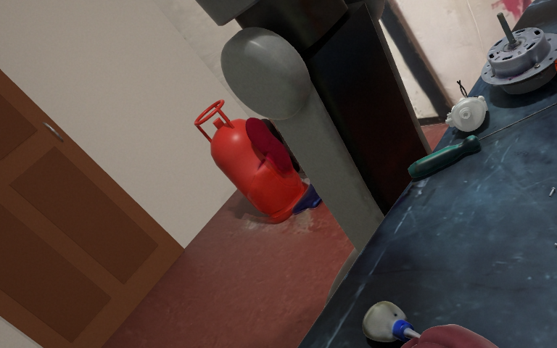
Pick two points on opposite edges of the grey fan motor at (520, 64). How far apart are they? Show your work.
True span ≈ 8.4 cm
Edge pixels: (512, 94), (531, 27)
Apparent span = √((531 − 512)² + (94 − 27)²) = 70 px
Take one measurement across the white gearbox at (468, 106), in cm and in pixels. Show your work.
True span ≈ 3.7 cm
Edge pixels: (456, 103), (485, 112)
Apparent span = √((485 − 456)² + (112 − 103)²) = 30 px
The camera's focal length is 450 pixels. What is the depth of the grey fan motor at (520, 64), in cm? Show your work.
Distance = focal length × true span / apparent span = 450 × 8.4 / 70 = 54.0 cm
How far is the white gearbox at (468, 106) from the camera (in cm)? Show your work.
Distance = focal length × true span / apparent span = 450 × 3.7 / 30 = 55.5 cm
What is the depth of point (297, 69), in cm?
60.2
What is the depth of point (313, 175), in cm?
79.6
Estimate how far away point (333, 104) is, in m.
0.663
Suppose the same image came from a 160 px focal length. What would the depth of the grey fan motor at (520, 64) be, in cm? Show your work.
Distance = focal length × true span / apparent span = 160 × 8.4 / 70 = 19.2 cm
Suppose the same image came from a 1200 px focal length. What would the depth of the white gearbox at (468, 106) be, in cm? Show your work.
Distance = focal length × true span / apparent span = 1200 × 3.7 / 30 = 148.0 cm
